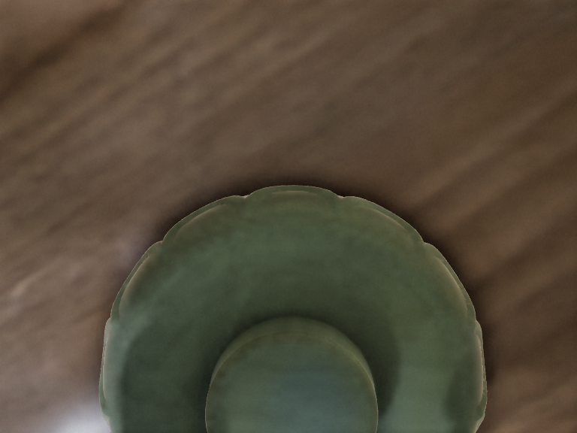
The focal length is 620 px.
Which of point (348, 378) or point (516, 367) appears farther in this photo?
point (516, 367)

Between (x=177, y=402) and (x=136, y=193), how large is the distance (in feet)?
0.128

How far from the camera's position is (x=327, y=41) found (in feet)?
0.367

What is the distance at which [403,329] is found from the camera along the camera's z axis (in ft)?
0.322

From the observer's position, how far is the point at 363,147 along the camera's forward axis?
113 mm

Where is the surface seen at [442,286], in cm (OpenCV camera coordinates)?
(2.5, 1.1, 9.9)

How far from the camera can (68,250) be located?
0.116 m

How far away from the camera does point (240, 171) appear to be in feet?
0.374

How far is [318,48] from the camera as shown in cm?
11.2

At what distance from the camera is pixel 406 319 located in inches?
3.86

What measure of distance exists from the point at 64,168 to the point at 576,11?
9.7cm

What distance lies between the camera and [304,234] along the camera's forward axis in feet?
0.320

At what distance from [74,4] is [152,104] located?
2.3 centimetres

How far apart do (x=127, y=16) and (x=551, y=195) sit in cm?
8.4

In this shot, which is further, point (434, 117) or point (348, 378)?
point (434, 117)

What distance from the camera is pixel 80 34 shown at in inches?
4.42

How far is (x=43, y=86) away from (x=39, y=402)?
6.0 centimetres

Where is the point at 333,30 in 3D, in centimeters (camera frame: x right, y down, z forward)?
(0.8, -3.4, 11.2)

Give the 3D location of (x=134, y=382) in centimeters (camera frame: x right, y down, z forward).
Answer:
(-2.5, 2.7, 10.0)

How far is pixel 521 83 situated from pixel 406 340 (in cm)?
5.2

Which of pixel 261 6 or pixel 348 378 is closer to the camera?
pixel 348 378
